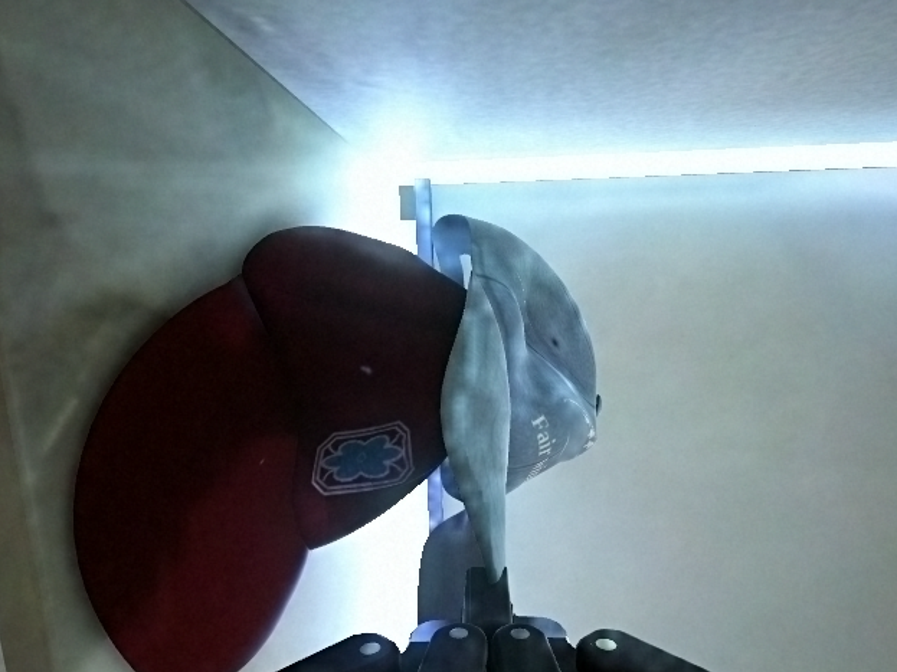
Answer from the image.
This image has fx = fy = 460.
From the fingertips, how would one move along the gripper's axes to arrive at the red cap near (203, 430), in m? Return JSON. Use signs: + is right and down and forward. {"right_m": -0.119, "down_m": -0.047, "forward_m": 0.049}
